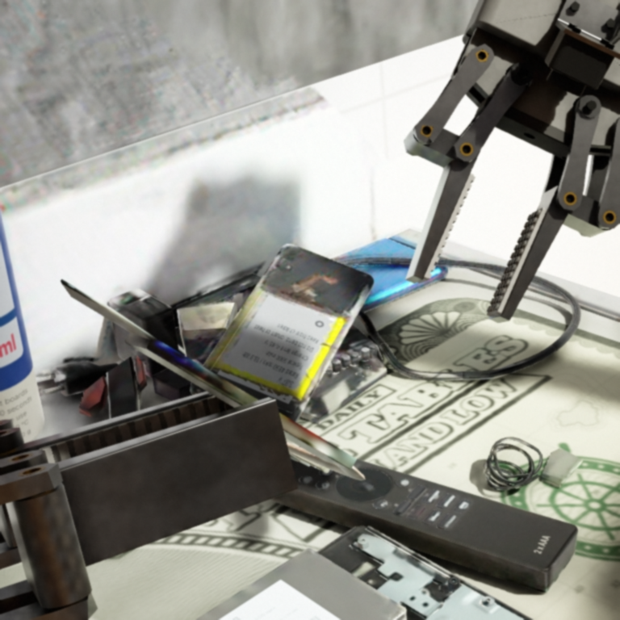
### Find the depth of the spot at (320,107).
approx. 93.1 centimeters

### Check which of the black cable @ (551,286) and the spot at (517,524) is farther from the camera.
the black cable @ (551,286)

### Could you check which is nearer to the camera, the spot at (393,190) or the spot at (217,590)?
the spot at (217,590)

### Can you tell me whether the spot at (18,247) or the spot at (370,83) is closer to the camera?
the spot at (18,247)

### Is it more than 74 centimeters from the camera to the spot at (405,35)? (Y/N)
Y

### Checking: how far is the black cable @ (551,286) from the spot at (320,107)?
approx. 22.4 centimeters

